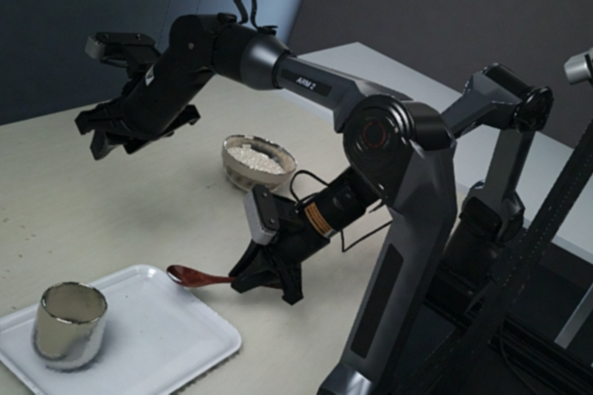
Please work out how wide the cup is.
about 7.1 centimetres

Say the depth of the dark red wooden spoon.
about 89.7 centimetres

